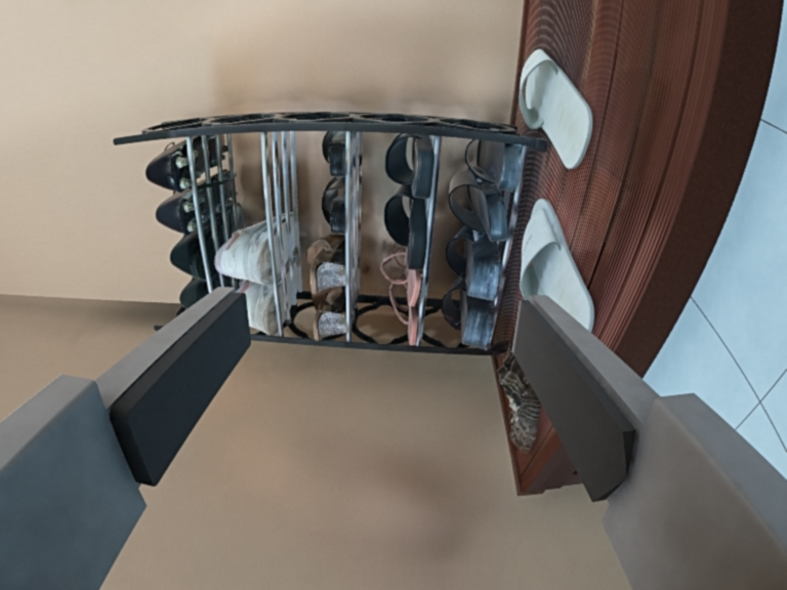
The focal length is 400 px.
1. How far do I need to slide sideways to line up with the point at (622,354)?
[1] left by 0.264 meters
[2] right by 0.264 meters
2
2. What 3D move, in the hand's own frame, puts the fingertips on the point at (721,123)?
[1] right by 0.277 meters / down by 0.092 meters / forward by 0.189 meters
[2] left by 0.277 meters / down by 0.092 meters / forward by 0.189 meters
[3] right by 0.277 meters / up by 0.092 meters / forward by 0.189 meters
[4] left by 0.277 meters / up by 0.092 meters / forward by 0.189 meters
3
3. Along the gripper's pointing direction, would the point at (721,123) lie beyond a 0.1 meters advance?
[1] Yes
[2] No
1
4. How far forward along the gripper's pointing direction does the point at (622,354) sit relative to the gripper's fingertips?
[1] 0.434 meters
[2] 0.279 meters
2
